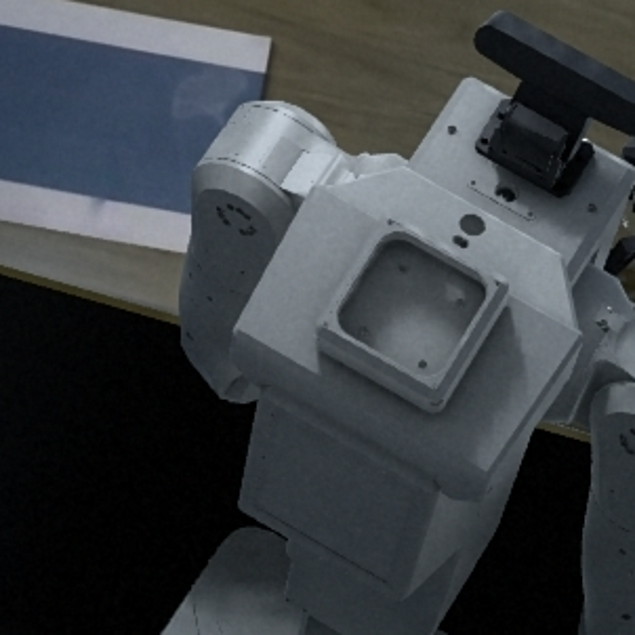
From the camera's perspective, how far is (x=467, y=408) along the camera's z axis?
3278mm

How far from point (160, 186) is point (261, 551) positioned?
607mm

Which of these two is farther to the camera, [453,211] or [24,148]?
[24,148]

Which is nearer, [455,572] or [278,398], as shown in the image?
[278,398]

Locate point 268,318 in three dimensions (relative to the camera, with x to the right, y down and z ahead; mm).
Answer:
(-43, 1, 3300)

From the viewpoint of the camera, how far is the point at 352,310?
3.295 metres

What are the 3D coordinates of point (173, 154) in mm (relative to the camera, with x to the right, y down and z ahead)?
(-168, -190, 4411)

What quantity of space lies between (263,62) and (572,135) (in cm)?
112.5

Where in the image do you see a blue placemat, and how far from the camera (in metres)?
(38, 89), 4.431 metres

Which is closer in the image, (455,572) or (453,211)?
(453,211)

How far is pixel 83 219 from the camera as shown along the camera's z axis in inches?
171.82

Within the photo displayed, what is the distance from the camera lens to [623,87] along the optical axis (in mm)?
3381

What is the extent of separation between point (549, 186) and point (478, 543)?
0.659m

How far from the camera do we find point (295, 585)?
4150mm

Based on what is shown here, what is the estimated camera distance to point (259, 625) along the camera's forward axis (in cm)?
474.2

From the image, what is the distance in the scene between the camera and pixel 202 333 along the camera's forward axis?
377.0 centimetres

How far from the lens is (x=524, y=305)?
3303mm

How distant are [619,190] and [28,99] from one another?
1150 millimetres
